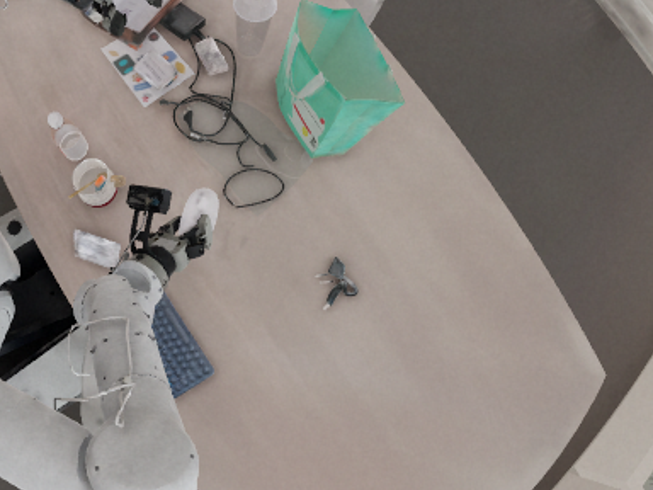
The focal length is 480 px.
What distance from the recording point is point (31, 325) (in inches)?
48.25

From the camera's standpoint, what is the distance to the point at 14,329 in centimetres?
118.3

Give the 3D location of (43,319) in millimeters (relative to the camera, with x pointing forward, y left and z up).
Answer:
(1281, 850, -236)

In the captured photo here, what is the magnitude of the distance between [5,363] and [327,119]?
1.261 meters

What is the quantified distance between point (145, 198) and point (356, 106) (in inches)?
16.56

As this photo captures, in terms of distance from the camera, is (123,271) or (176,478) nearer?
(176,478)

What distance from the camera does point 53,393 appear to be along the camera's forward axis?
3.957 ft

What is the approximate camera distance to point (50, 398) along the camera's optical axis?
1.203 metres

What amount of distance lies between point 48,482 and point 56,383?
1.039 meters

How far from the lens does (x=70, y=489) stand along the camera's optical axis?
1.111ft

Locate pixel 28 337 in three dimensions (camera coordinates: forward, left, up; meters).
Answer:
(1.229, 0.877, -0.289)

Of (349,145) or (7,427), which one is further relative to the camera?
(349,145)

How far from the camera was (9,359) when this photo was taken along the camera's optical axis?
4.264 ft

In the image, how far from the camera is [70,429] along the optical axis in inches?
14.92

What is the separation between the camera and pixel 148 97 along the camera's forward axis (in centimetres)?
101.6

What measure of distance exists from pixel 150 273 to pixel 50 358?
2.642 ft

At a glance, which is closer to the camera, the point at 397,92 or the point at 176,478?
the point at 176,478
